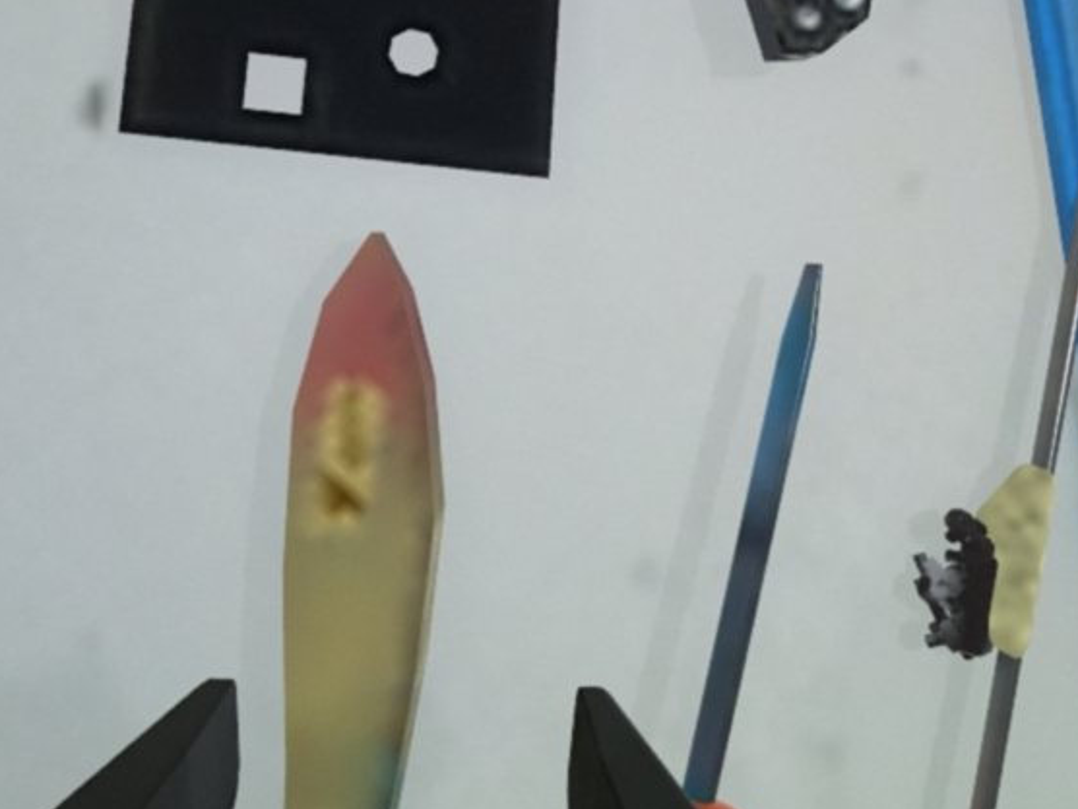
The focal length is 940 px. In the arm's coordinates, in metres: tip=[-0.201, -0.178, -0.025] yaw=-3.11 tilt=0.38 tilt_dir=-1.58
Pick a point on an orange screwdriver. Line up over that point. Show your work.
Orange screwdriver: at (801, 342)
Spot straight below the gripper: (411, 692)
Error right in the image ≈ 0.047 m
Error up in the image ≈ 0.045 m
Image right, in the arm's axes = (cos(yaw), sin(yaw)) = (cos(-3.11), sin(-3.11)) = (-1.000, -0.032)
Image up, in the arm's axes = (-sin(yaw), cos(yaw)) = (0.032, -1.000)
Move = error right · image right + error up · image up = 0.047 · (-1.000, -0.032) + 0.045 · (0.032, -1.000) = (-0.046, -0.047) m
Goal = tip + move = (-0.201, -0.178) + (-0.046, -0.047) = (-0.247, -0.225) m
Distance to move = √((-0.046)² + (-0.047)²) = 0.066 m
Lined up before the move (within 0.02 m)? 0.066 ≥ 0.02, so no
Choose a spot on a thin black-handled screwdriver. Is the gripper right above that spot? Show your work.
Thin black-handled screwdriver: at (995, 573)
Spot straight below the gripper: (411, 692)
Error right in the image ≈ 0.077 m
Error up in the image ≈ 0.015 m
Image right, in the arm's axes = (cos(yaw), sin(yaw)) = (cos(-3.11), sin(-3.11)) = (-1.000, -0.032)
Image up, in the arm's axes = (-sin(yaw), cos(yaw)) = (0.032, -1.000)
Move = error right · image right + error up · image up = 0.077 · (-1.000, -0.032) + 0.015 · (0.032, -1.000) = (-0.077, -0.017) m
Goal = tip + move = (-0.201, -0.178) + (-0.077, -0.017) = (-0.278, -0.195) m
Distance to move = √((-0.077)² + (-0.017)²) = 0.079 m
Lined up (within 0.02 m)? 0.079 ≥ 0.02, so no
